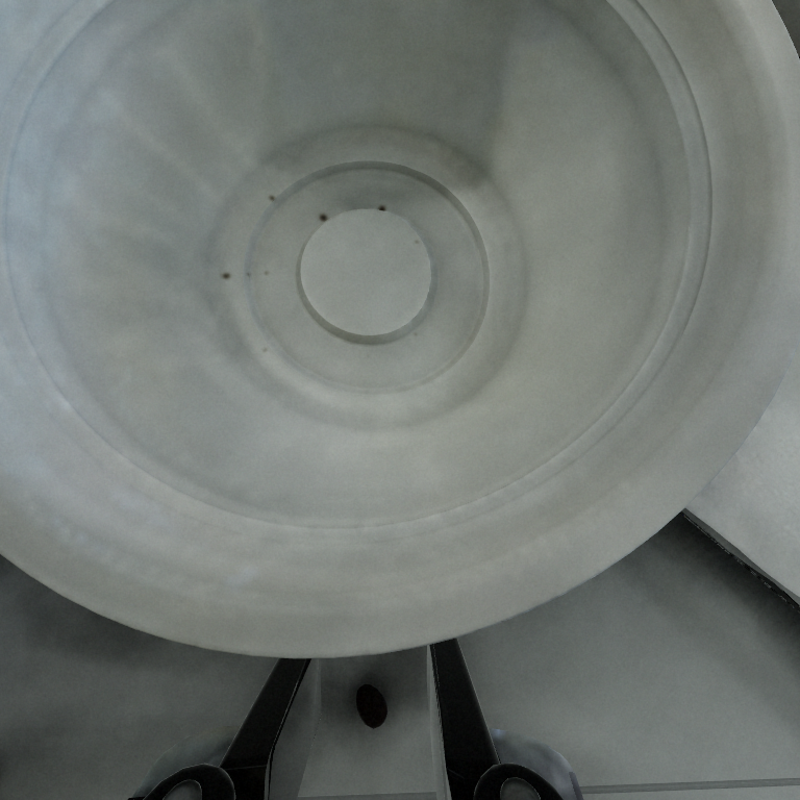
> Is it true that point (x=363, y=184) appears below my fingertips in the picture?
No
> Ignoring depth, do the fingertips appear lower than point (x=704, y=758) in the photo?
No
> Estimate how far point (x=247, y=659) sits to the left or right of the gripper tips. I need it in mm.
Left 35 mm
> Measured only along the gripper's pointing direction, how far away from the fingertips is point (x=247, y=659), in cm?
0.8 cm
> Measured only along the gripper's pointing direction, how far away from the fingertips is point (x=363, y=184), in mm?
6 mm
